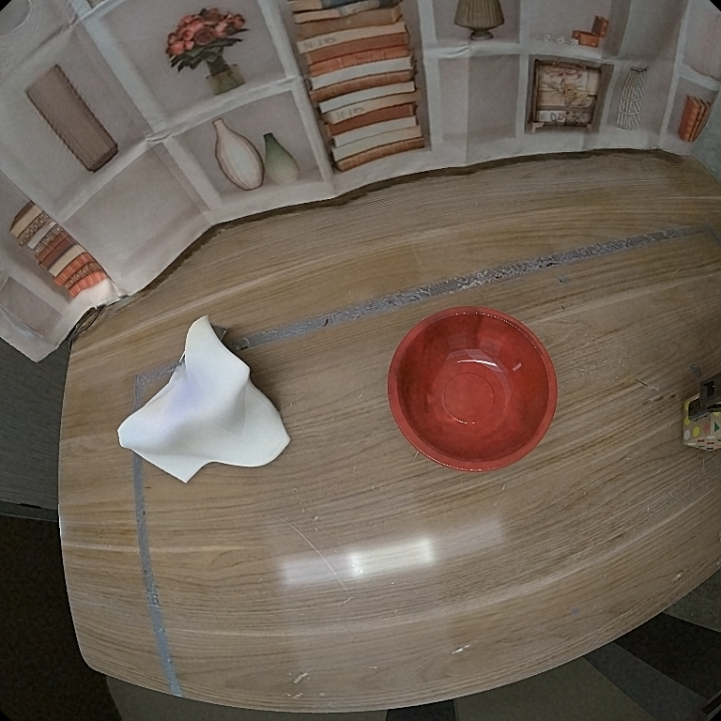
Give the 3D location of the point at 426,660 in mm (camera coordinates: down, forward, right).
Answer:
(305, 254, 67)

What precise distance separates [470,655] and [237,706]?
284mm

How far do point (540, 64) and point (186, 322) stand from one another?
0.66 meters

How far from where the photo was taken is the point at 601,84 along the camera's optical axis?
33.2 cm

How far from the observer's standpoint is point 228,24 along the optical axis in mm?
229

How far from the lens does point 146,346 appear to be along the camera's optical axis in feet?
1.53

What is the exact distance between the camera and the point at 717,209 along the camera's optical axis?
39.2cm

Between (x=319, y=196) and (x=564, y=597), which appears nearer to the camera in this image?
(x=564, y=597)

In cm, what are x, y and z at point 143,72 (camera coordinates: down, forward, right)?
(-33.8, 24.7, -25.5)

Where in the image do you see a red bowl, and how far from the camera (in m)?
(452, 370), 0.369 m

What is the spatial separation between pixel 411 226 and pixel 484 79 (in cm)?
24.6

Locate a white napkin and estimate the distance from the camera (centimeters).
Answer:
[176,440], 32.8 centimeters

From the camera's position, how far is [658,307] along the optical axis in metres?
0.35

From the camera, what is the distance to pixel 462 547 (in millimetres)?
299

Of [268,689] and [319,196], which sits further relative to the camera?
[319,196]

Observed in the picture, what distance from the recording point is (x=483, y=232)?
0.44 meters

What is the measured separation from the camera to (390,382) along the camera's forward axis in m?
0.32

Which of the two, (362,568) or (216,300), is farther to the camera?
(216,300)

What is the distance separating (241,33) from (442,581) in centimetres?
61.8
